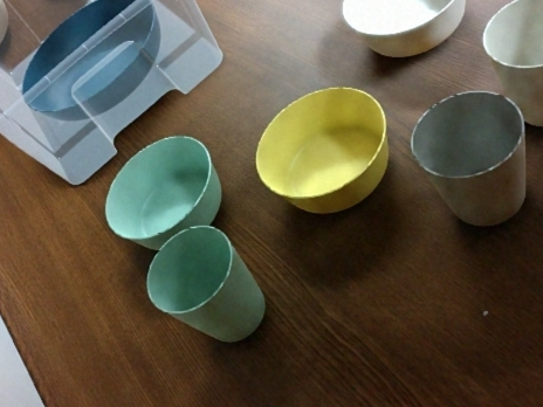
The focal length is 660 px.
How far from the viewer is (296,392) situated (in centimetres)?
50.5

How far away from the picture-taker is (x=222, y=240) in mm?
524

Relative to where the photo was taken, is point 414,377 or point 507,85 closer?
point 414,377

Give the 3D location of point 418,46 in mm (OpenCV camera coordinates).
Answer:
(137, -147, 624)

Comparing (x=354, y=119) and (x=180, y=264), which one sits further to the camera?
(x=354, y=119)

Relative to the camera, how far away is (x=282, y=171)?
2.030ft

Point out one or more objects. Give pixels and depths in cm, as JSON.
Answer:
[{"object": "green cup", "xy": [192, 277], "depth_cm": 55.8}, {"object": "grey cup", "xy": [449, 153], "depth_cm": 52.0}, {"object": "mint green bowl", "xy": [181, 184], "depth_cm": 68.4}, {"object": "yellow bowl", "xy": [334, 125], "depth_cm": 62.8}]

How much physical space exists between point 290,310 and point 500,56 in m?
0.264

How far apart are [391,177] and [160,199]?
0.804ft

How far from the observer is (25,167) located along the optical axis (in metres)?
0.837

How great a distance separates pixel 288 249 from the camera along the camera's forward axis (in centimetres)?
58.3

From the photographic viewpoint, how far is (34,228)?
75.8cm

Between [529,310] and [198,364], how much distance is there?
10.42 inches

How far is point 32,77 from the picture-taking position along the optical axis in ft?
2.798

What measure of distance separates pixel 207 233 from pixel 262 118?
204 mm

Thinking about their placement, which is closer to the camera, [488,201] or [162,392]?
[488,201]

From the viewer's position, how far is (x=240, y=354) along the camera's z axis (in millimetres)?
544

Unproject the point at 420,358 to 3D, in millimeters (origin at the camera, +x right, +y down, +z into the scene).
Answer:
(107, 111, 479)
